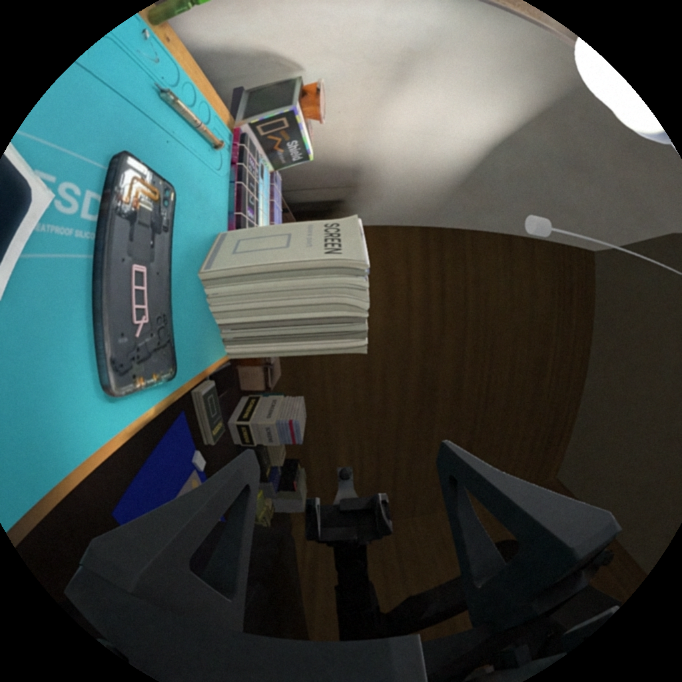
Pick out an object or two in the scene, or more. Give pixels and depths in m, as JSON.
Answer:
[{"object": "magenta packet", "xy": [232, 201], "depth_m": 0.288}, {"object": "blue flat sheet", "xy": [163, 464], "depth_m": 0.430}, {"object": "dark grey phone", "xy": [126, 224], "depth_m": 0.113}, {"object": "off-white packet", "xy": [307, 247], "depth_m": 0.239}, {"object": "black shiny-edged box", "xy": [277, 120], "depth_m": 0.289}]

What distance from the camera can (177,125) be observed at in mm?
148

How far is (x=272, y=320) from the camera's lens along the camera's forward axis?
0.273 metres

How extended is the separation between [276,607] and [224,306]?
48.8 centimetres

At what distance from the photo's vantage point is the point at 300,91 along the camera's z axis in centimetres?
26.2

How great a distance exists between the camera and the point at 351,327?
279mm

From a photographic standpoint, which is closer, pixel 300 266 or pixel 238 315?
pixel 300 266

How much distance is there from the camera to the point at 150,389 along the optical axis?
0.493 ft

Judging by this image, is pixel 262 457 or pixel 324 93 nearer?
pixel 324 93

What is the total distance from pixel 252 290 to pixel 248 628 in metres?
0.410

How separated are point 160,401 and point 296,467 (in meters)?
1.114

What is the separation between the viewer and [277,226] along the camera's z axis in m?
0.266

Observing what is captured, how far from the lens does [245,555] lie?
7.2 centimetres

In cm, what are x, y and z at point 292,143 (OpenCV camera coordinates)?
(-8.3, -33.6, 36.1)

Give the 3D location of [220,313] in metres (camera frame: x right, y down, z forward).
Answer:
(-0.127, -0.029, 0.258)

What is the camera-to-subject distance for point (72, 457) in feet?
0.237

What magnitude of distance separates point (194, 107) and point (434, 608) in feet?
2.921
